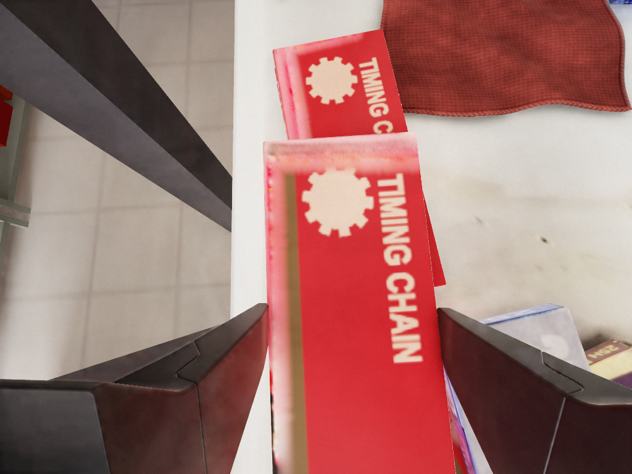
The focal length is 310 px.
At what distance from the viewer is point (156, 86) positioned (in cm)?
70.8

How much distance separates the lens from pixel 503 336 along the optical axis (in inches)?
3.18

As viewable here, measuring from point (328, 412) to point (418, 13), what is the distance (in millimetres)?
236

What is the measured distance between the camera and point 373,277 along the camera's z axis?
0.345 feet

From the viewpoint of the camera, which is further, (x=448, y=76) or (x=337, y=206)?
(x=448, y=76)

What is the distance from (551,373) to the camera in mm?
63

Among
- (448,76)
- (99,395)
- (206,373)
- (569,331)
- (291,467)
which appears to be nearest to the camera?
(99,395)

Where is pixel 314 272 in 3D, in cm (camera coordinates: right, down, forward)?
(-0.1, 1.2, 10.6)

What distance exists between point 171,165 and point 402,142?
32.82 inches

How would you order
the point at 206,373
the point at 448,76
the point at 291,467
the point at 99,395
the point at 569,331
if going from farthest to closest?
the point at 448,76, the point at 569,331, the point at 291,467, the point at 206,373, the point at 99,395

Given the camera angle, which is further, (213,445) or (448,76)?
(448,76)

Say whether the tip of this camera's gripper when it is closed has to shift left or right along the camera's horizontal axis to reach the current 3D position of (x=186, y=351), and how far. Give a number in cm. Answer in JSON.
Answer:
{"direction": "left", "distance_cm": 3.9}

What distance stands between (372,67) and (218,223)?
4.701 feet

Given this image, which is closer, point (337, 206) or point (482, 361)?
point (482, 361)

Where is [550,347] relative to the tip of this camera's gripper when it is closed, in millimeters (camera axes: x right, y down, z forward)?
(90, 18, 25)

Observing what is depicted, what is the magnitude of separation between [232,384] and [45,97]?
688 millimetres

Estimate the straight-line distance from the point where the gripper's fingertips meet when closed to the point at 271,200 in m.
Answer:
0.05

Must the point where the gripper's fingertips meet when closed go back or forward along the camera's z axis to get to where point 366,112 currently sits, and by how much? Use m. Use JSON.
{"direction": "forward", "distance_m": 0.047}

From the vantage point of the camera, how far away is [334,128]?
0.15 metres

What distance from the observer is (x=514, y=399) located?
68 mm

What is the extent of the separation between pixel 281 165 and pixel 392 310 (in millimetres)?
63

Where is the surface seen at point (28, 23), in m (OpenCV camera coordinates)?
(-0.363, -0.271, 0.395)

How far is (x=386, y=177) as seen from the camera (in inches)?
4.36

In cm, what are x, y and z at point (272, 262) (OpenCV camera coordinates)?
(-1.5, 0.9, 10.7)

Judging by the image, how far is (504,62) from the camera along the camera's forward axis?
0.20 metres

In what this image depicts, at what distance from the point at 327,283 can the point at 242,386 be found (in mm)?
41

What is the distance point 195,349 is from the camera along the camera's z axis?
70 millimetres
